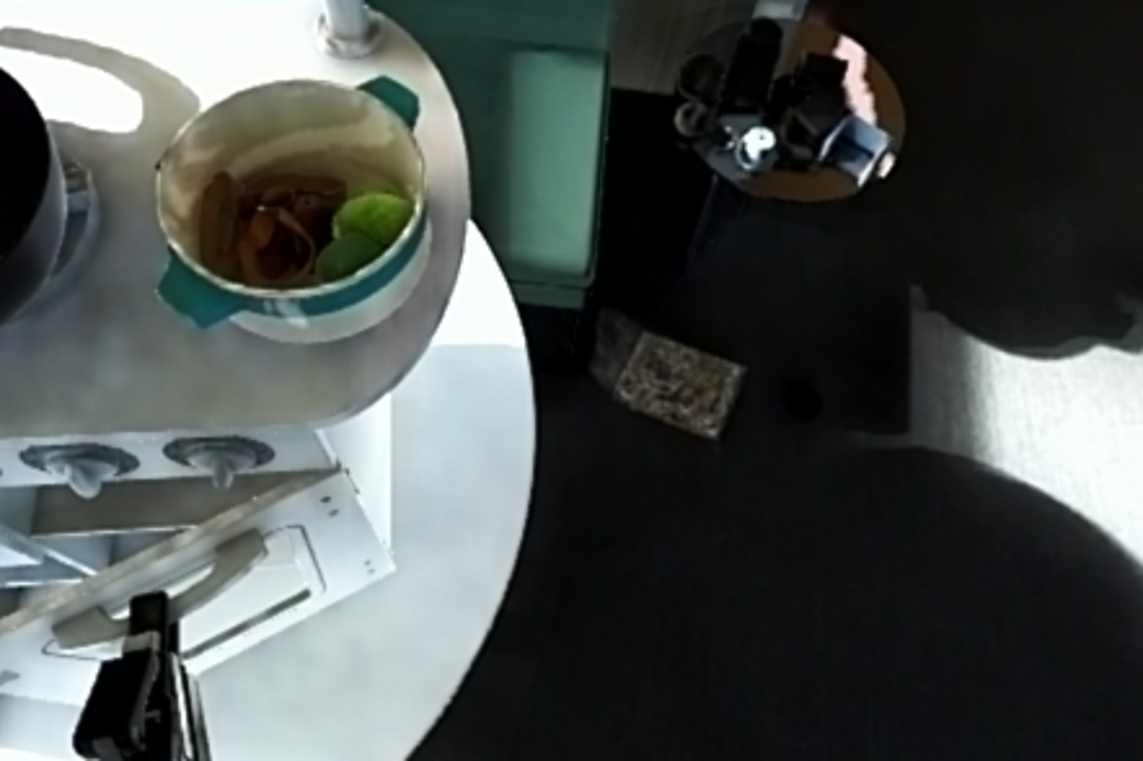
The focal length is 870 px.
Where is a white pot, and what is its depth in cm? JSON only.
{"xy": [309, 112], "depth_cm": 45.2}
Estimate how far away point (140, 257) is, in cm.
48.6
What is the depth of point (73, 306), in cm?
47.1
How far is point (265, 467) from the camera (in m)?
0.524
